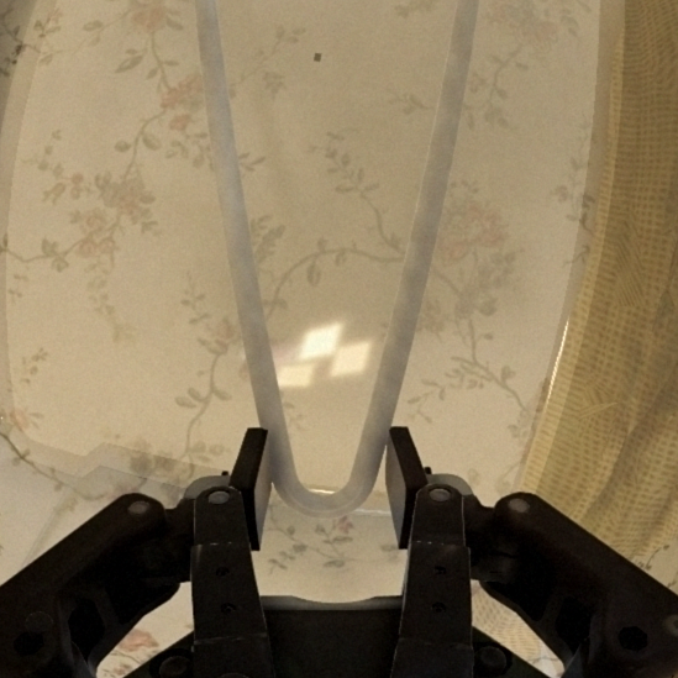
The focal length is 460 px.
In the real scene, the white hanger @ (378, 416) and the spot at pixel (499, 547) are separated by 5.7 cm, point to point.
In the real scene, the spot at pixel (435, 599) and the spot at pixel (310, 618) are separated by 2.2 cm, point to point.
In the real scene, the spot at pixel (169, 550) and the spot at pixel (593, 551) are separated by 9.2 cm, point to point.
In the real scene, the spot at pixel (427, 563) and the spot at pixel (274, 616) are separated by 2.9 cm, point to point.
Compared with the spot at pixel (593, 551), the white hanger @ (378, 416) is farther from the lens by 6.1 cm.
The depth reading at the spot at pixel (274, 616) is 7.1 cm.
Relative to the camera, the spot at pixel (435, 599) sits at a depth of 6.7 cm.
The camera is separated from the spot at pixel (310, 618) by 7.1 cm.
